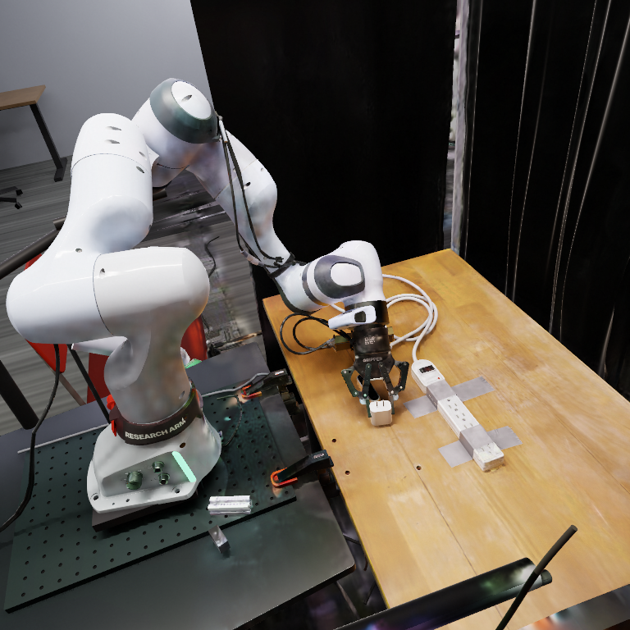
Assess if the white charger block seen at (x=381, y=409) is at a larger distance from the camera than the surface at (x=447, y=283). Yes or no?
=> no
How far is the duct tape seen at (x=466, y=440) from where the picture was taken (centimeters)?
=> 93.3 centimetres
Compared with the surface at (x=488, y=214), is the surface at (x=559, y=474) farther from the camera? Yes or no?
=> no
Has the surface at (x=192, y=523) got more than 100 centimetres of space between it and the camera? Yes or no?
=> no
